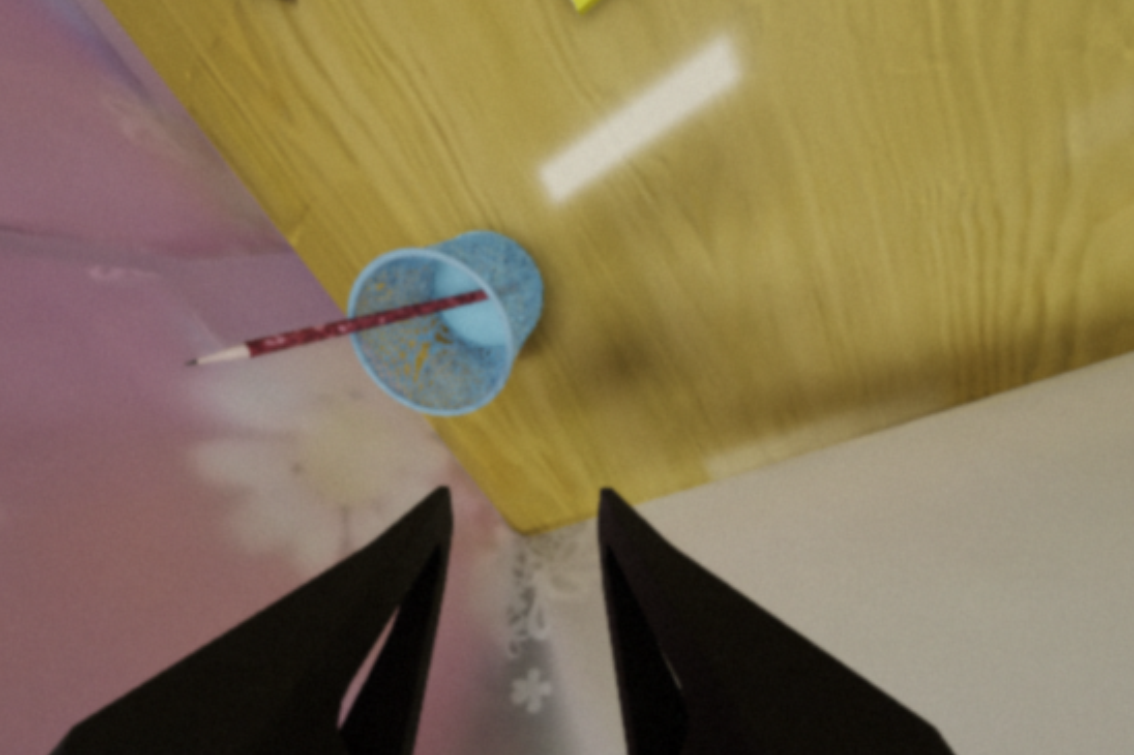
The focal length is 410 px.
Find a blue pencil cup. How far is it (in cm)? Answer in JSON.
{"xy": [483, 323], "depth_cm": 30.9}
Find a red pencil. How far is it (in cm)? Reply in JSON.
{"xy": [257, 348], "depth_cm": 18.2}
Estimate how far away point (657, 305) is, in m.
0.28
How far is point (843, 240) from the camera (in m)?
0.24
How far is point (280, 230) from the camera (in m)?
0.31
